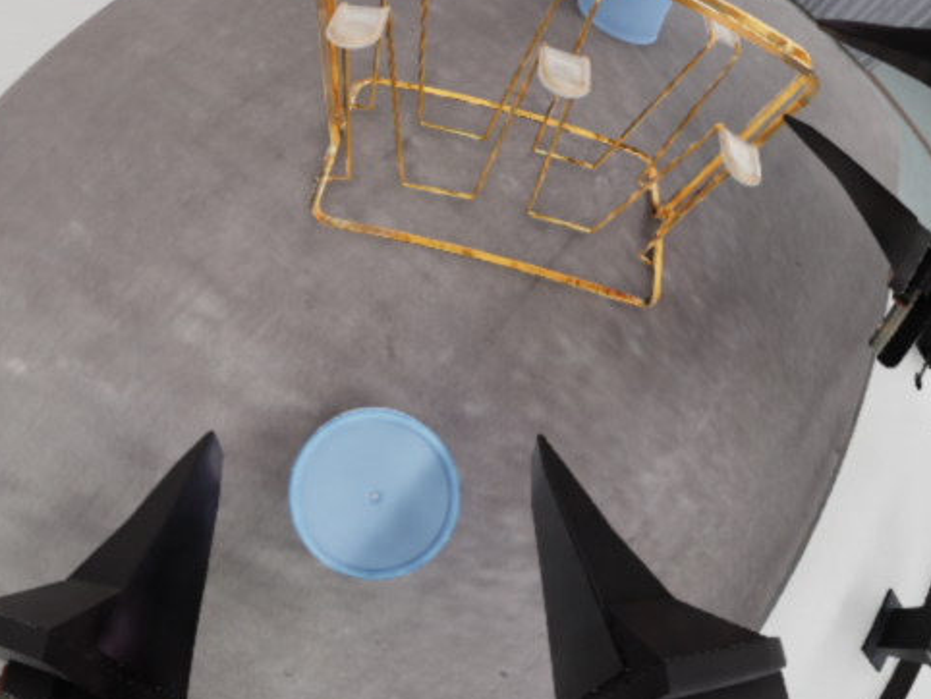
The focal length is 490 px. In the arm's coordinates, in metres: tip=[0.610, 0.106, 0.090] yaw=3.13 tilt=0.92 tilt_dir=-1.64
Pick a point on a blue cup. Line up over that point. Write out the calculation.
Blue cup: at (379, 477)
Where the gripper would land: (373, 448)
Gap right in the image ≈ 0.002 m
Gap up in the image ≈ -0.009 m
Image right, in the arm's axes = (cos(yaw), sin(yaw)) = (cos(3.13), sin(3.13)) = (-1.000, 0.012)
Image up, in the arm's axes = (-sin(yaw), cos(yaw)) = (-0.012, -1.000)
Move = gap right * image right + gap up * image up = 0.002 * (-1.000, 0.012) + (-0.009) * (-0.012, -1.000) = (-0.002, 0.009) m
Goal = tip + move = (0.610, 0.106) + (-0.002, 0.009) = (0.608, 0.115) m
Length of the move = sqrt((-0.002)^2 + 0.009^2) = 0.009 m
Already lined up (within 0.02 m)? 0.009 < 0.02, so yes
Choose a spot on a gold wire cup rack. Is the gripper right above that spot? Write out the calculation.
Gold wire cup rack: at (734, 155)
Where the gripper would land: (373, 448)
Gap right in the image ≈ 0.140 m
Gap up in the image ≈ 0.112 m
Image right, in the arm's axes = (cos(yaw), sin(yaw)) = (cos(3.13), sin(3.13)) = (-1.000, 0.012)
Image up, in the arm's axes = (-sin(yaw), cos(yaw)) = (-0.012, -1.000)
Move = gap right * image right + gap up * image up = 0.140 * (-1.000, 0.012) + 0.112 * (-0.012, -1.000) = (-0.141, -0.110) m
Goal = tip + move = (0.610, 0.106) + (-0.141, -0.110) = (0.469, -0.004) m
Length of the move = sqrt((-0.141)^2 + (-0.110)^2) = 0.179 m
Lined up (within 0.02 m)? 0.179 >= 0.02, so no
